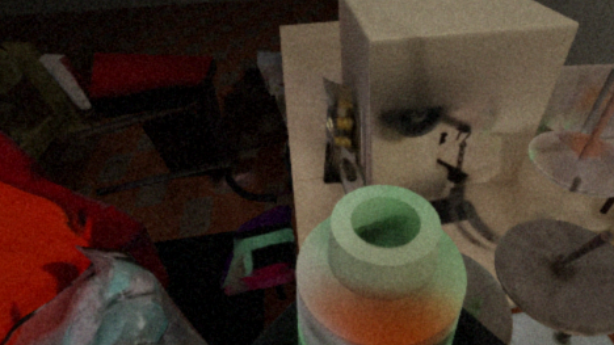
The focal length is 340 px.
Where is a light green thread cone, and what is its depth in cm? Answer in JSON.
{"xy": [402, 303], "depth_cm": 6.7}
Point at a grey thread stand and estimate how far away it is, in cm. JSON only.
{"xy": [576, 298], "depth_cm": 27.0}
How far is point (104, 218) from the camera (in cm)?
74.3
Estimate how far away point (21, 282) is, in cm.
57.1
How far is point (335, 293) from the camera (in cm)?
6.9
